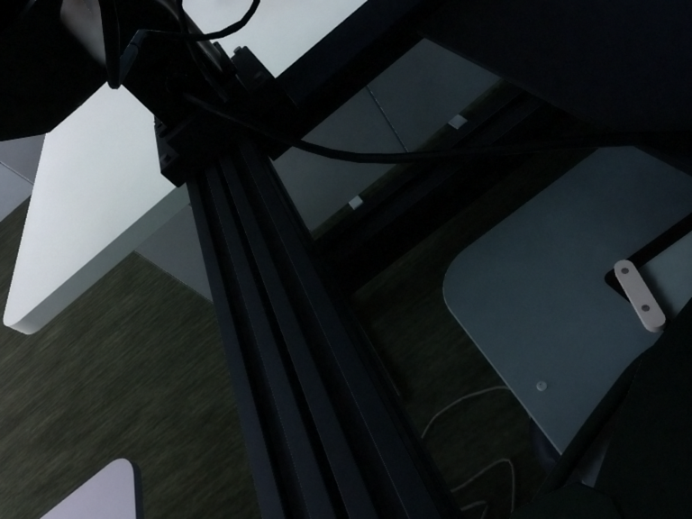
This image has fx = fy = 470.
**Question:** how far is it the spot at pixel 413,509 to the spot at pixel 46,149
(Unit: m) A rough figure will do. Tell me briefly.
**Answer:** My estimate is 1.00 m.

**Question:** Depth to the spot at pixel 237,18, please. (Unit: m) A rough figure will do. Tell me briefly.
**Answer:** I'd say 0.73 m.

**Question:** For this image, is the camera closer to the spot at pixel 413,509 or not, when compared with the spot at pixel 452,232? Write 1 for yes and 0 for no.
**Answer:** 1

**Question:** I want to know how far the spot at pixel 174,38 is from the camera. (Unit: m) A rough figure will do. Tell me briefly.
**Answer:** Depth: 0.31 m.

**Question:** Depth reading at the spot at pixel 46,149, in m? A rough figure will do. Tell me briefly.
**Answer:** I'd estimate 0.90 m.

